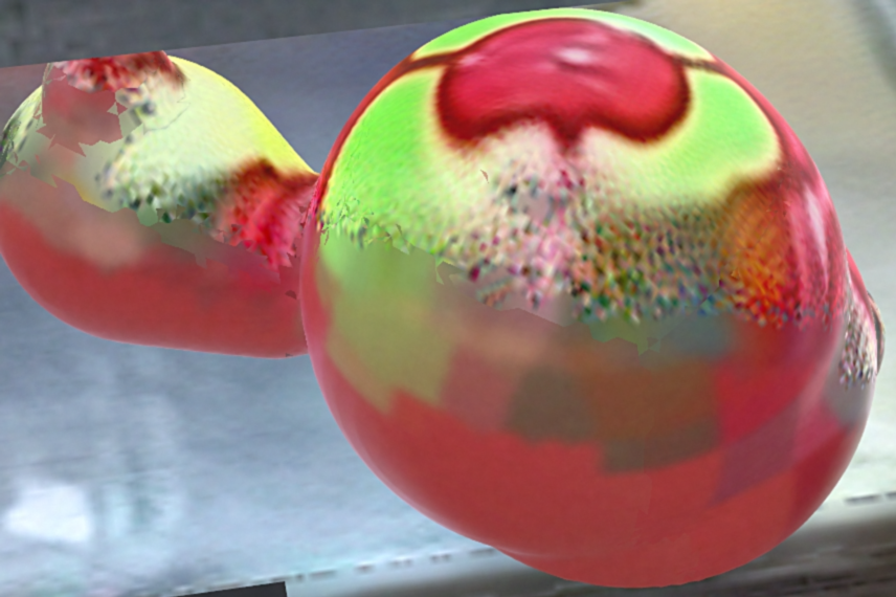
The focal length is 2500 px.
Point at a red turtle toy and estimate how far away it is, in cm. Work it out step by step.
Position in the image: (532, 193)
Edge pixels: (348, 441), (581, 8)
Size in pixels = √((581 - 348)² + (441 - 8)²) = 492 px
Physical size ≈ 6.8 cm
Depth = focal length · physical size / size in pixels = 2500 · 6.8 / 492 = 34.6 cm
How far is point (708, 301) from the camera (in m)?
0.33
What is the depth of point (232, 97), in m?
0.36
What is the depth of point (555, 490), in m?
0.34
